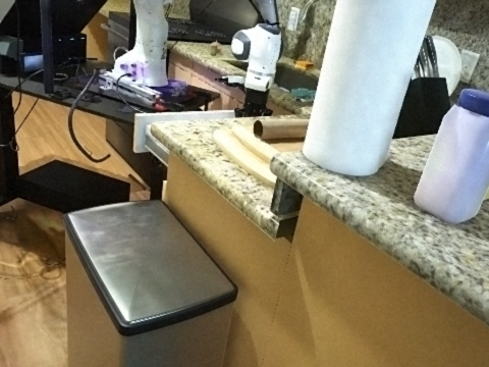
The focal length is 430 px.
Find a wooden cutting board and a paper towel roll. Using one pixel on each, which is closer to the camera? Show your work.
Wooden cutting board: at (259, 171), depth ≈ 90.1 cm
Paper towel roll: at (362, 64), depth ≈ 63.0 cm
Comparison: 63.0 < 90.1
Closer: paper towel roll
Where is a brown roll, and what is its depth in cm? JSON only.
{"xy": [276, 129], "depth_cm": 102.4}
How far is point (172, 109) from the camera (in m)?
1.523
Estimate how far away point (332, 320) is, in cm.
72.4
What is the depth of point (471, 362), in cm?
53.9
